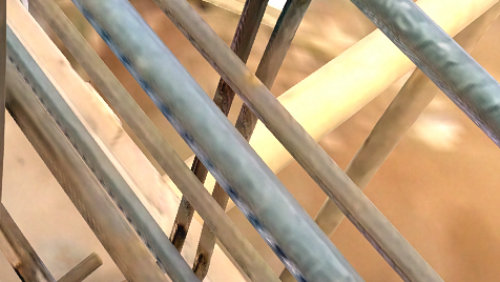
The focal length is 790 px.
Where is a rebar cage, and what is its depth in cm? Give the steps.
Pixel: (338, 278)
Endpoints: (207, 169), (244, 137)
Span in pixels = √((244 − 207)² + (169 − 137)²) = 49 px
True span ≈ 1.1 cm
Depth = focal length × true span ÷ span in pixels = 790 × 1.1 ÷ 49 = 17.7 cm
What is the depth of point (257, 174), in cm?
17.6
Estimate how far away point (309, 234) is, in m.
0.170
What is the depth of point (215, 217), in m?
0.342
